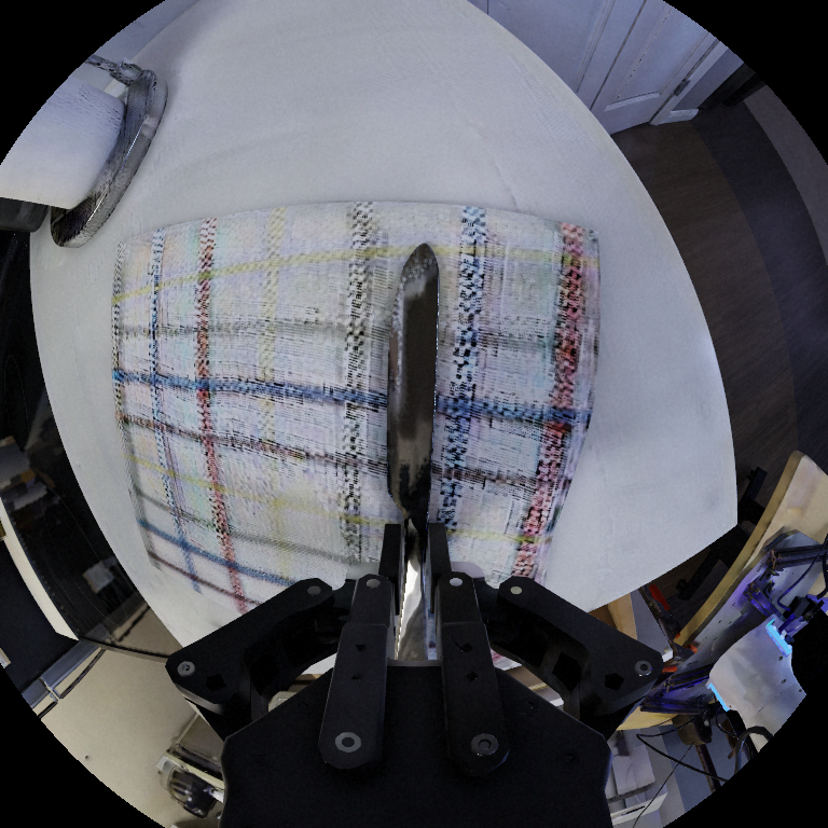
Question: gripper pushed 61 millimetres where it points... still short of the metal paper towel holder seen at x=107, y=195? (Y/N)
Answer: N.

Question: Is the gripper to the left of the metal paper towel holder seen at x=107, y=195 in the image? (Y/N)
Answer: N.

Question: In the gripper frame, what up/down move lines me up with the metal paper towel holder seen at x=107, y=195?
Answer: Up 211 millimetres.

